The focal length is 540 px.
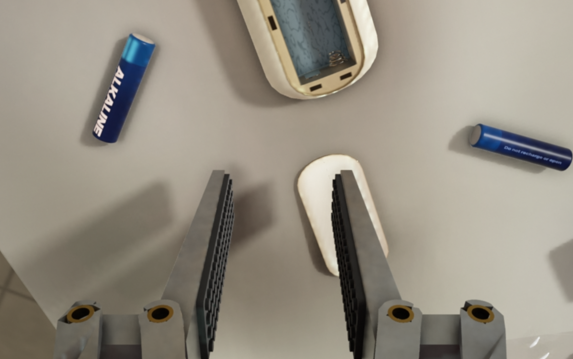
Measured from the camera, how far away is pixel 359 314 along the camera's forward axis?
0.451ft

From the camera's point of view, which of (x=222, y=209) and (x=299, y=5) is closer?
(x=222, y=209)

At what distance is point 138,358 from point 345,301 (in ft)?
0.21

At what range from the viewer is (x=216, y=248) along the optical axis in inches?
6.28

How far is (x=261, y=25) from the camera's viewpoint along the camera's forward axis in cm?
18.9

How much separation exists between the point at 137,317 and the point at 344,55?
12.8cm

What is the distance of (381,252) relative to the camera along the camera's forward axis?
0.504 ft

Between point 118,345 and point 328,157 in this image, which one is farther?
point 328,157

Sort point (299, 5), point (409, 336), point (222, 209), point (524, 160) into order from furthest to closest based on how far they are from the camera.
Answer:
1. point (524, 160)
2. point (299, 5)
3. point (222, 209)
4. point (409, 336)

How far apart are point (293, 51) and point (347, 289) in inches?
3.85

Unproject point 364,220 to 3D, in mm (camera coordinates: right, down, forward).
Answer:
(24, 13, 169)

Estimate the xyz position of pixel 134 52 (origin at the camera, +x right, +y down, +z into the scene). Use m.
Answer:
(-0.056, -0.047, 0.199)

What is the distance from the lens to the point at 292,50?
0.678 ft

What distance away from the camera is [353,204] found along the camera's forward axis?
0.18 m

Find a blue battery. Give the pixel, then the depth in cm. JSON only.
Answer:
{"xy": [118, 96], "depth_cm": 20.5}

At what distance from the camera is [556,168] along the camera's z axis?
0.23 meters

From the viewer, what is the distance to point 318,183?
0.23 meters
